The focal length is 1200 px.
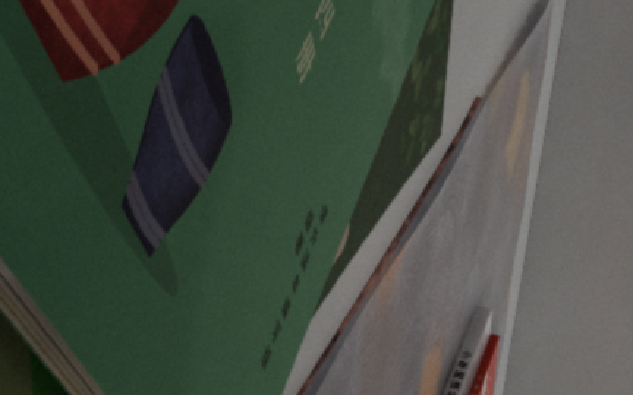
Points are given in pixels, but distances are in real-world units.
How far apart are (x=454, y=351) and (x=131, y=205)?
1.333ft

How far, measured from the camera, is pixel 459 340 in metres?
0.54

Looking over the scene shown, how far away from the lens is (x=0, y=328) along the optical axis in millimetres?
142

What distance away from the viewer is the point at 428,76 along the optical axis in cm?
29.2

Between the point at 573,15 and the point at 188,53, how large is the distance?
0.52m

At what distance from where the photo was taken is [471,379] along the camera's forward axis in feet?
1.77

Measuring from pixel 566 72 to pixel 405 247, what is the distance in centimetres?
30.6

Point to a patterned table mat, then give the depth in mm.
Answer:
(400, 356), 419 mm

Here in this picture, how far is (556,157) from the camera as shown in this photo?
2.231 ft

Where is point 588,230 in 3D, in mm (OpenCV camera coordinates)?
(159, 19, 695)

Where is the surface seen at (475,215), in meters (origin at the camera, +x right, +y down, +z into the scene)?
(0.067, 0.008, 0.502)

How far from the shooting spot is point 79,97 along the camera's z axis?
0.403ft

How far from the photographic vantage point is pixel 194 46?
0.480 ft

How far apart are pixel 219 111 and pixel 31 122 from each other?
4.5 cm

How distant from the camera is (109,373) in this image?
0.471ft
